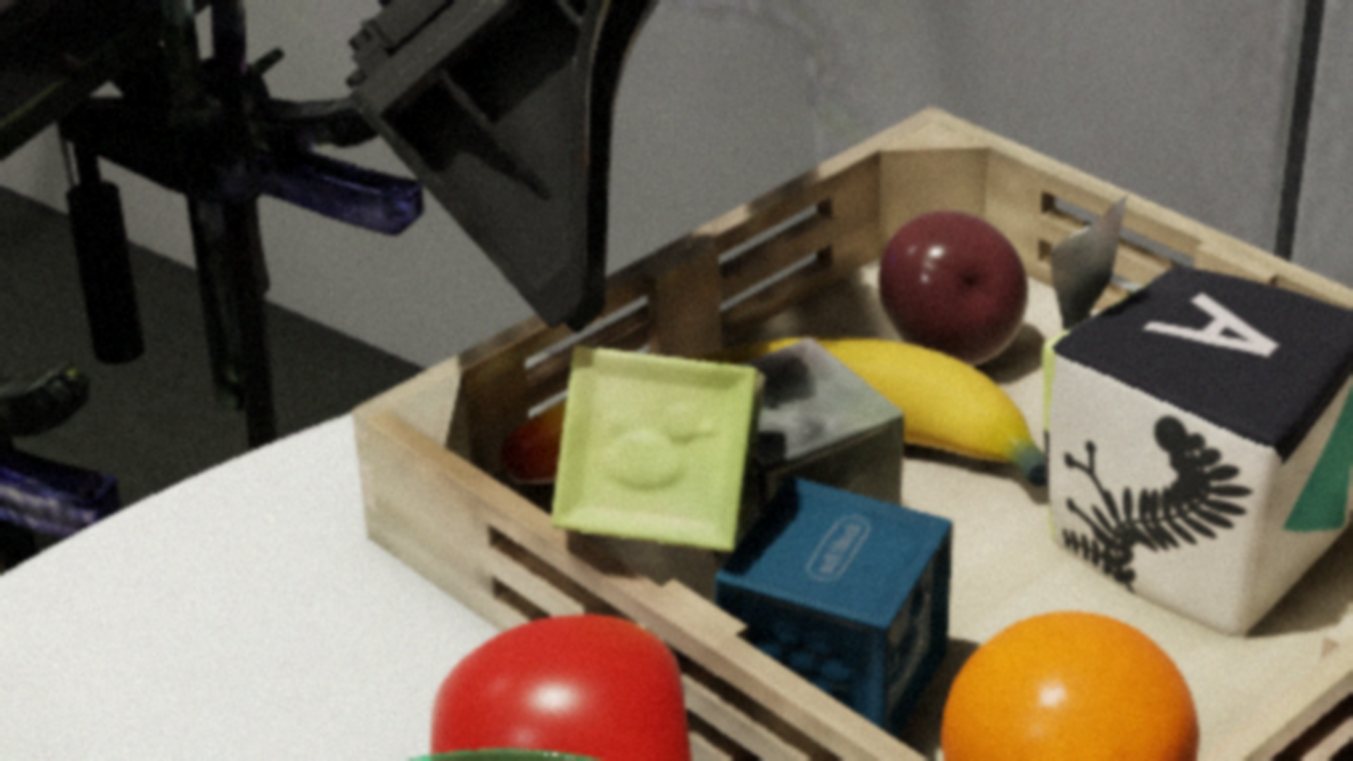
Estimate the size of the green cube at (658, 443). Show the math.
True span ≈ 5.3 cm
Edges: (646, 541), (670, 357)
Span in pixels = √((670 - 646)² + (541 - 357)²) = 186 px
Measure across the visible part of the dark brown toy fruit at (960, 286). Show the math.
True span ≈ 5.4 cm
Edges: (880, 258), (1025, 309)
Span in pixels = √((1025 - 880)² + (309 - 258)²) = 154 px
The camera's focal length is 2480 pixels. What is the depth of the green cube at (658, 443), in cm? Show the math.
Depth = focal length · true span / span in pixels = 2480 · 5.3 / 186 = 70.7 cm
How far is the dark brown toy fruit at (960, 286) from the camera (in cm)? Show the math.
Depth = focal length · true span / span in pixels = 2480 · 5.4 / 154 = 87.0 cm
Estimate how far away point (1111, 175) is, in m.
1.644
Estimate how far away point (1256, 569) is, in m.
0.753
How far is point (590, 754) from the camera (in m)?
0.650
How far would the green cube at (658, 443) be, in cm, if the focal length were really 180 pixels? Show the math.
Depth = focal length · true span / span in pixels = 180 · 5.3 / 186 = 5.1 cm
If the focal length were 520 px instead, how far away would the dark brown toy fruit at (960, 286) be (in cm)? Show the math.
Depth = focal length · true span / span in pixels = 520 · 5.4 / 154 = 18.2 cm
